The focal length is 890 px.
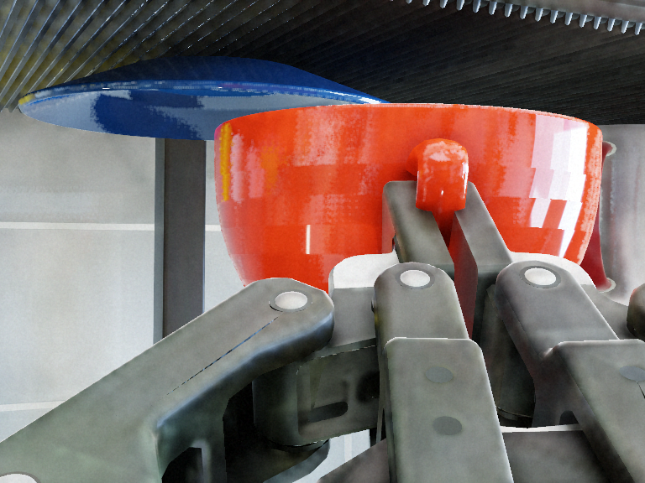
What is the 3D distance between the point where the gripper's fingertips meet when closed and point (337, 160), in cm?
2.2

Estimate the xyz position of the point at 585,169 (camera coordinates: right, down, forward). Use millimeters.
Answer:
(57, -16, 194)

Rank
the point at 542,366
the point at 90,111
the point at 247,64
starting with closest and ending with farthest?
the point at 542,366
the point at 247,64
the point at 90,111

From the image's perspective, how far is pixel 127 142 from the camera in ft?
1.756

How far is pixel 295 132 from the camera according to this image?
183mm

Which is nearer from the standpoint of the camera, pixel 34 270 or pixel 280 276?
pixel 280 276

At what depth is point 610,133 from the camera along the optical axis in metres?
0.470

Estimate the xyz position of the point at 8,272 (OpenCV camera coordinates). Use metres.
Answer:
(-0.179, 0.018, 0.508)

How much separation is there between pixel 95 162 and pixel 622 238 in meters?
0.301

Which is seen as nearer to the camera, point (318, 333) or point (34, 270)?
point (318, 333)

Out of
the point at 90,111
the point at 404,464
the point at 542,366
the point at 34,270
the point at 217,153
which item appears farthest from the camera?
the point at 34,270

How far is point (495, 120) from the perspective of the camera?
17.8 centimetres

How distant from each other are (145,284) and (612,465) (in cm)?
46.8

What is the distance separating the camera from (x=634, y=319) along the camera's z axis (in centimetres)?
12.6

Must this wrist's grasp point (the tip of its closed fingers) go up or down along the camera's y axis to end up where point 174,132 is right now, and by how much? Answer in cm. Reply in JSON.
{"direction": "up", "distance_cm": 4.7}

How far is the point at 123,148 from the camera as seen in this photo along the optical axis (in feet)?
1.753

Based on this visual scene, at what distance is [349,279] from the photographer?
0.140 metres

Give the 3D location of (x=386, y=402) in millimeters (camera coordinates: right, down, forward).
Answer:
(7, 18, 101)

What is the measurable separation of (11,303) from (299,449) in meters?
0.418

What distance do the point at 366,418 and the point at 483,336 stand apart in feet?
0.080

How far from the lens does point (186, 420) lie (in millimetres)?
104

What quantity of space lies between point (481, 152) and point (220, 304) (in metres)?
0.077

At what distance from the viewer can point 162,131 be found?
0.398 m

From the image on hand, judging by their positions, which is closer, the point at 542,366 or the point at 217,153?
the point at 542,366

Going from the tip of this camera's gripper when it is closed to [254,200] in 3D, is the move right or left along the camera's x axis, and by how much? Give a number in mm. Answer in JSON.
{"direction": "left", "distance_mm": 35}

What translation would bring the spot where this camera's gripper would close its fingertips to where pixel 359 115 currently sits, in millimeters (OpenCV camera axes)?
(-13, -22, 2)

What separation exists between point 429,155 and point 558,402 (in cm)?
5.9
